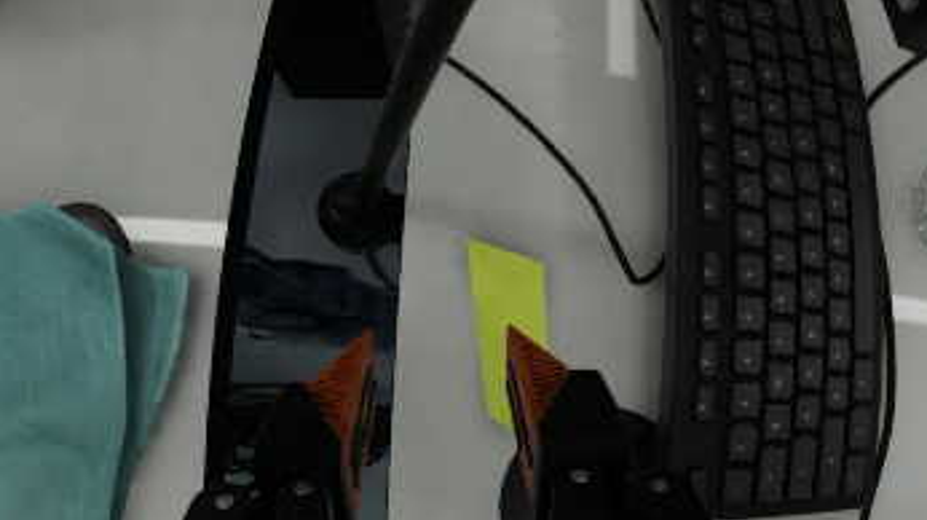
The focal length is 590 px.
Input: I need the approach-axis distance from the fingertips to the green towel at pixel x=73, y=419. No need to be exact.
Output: 0.03 meters.
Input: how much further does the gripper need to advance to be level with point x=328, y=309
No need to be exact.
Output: 0.28 meters.
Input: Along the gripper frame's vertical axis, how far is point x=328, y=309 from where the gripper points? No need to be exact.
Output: 0.12 meters down.
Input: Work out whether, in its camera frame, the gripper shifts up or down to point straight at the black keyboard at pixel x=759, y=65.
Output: Up.
